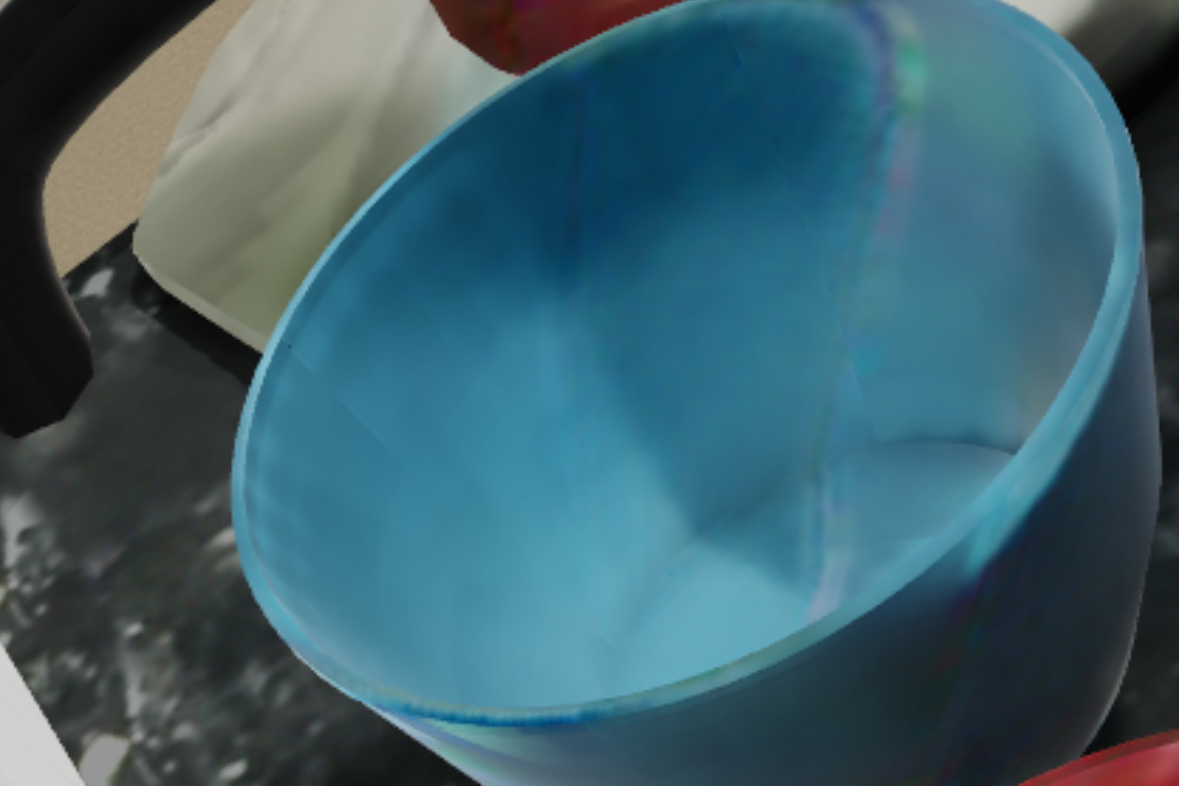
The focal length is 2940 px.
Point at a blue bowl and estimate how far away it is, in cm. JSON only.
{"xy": [555, 527], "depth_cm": 37.6}
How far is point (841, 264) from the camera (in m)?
0.37
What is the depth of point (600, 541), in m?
0.38
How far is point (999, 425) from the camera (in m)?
0.37
